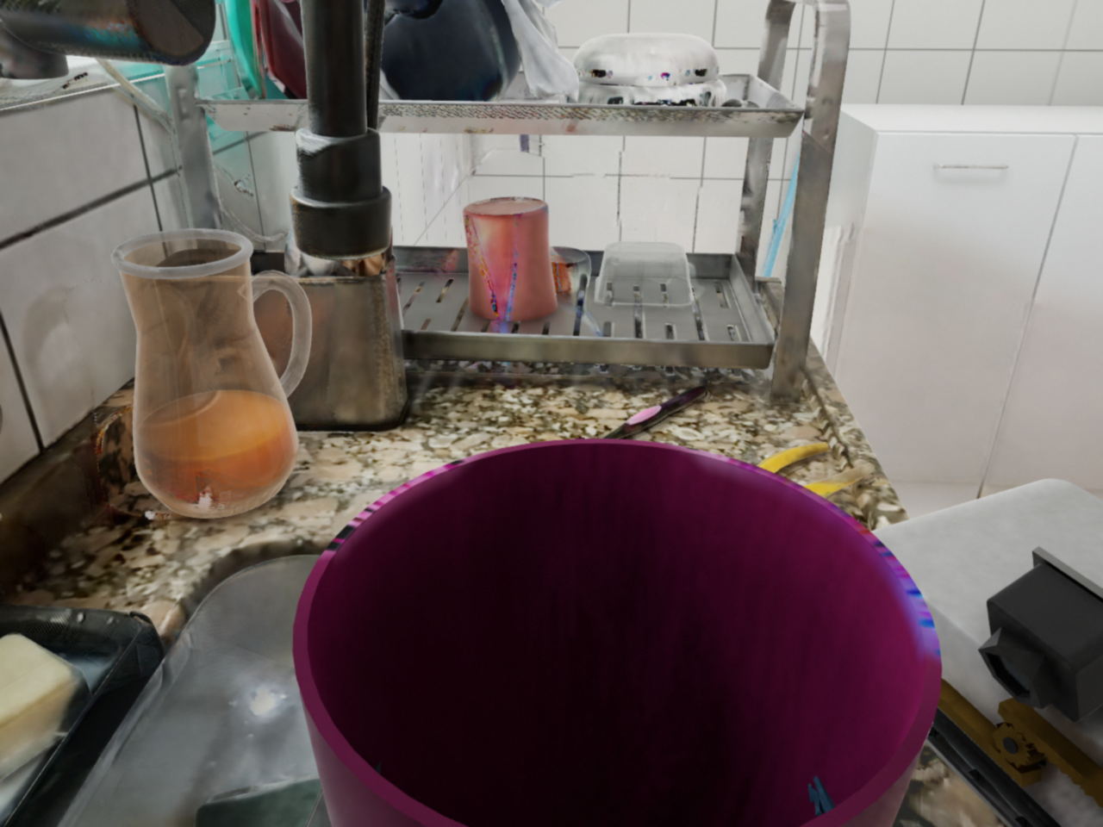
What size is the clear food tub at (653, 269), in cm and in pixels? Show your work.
True size ≈ 9.1 cm
Edge pixels: (599, 273), (689, 275)
Size in pixels = sqrt((689 - 599)^2 + (275 - 273)^2) = 90 px
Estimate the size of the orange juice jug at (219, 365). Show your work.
True size ≈ 18.8 cm
Edge pixels: (204, 228), (237, 514)
Size in pixels = sqrt((237 - 204)^2 + (514 - 228)^2) = 288 px
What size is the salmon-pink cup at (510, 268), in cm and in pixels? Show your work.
True size ≈ 12.8 cm
Edge pixels: (505, 197), (514, 321)
Size in pixels = sqrt((514 - 505)^2 + (321 - 197)^2) = 124 px
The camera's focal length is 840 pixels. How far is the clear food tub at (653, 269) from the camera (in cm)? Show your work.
Distance from the camera = focal length * true size / size in pixels = 840 * 9.1 / 90 = 84.9 cm
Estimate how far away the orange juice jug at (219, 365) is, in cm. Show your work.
Distance from the camera = focal length * true size / size in pixels = 840 * 18.8 / 288 = 54.8 cm
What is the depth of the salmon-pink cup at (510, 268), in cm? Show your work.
Distance from the camera = focal length * true size / size in pixels = 840 * 12.8 / 124 = 86.7 cm
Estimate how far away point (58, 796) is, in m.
0.364
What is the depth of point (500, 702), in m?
0.185
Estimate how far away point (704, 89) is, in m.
0.729
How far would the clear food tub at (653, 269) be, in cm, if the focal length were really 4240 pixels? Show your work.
Distance from the camera = focal length * true size / size in pixels = 4240 * 9.1 / 90 = 428.7 cm
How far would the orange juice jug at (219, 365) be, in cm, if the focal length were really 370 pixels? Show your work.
Distance from the camera = focal length * true size / size in pixels = 370 * 18.8 / 288 = 24.2 cm
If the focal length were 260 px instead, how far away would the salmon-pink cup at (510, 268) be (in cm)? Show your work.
Distance from the camera = focal length * true size / size in pixels = 260 * 12.8 / 124 = 26.8 cm
